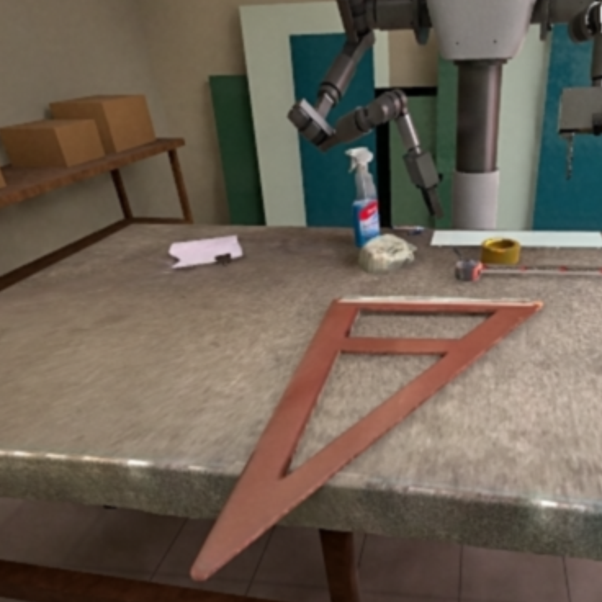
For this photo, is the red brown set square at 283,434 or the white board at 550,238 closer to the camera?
The red brown set square.
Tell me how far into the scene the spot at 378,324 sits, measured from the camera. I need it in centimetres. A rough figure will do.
About 123 cm.
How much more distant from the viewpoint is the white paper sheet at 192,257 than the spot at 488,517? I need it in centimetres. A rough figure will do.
About 105 cm.
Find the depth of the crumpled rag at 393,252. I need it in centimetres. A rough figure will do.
About 156 cm.
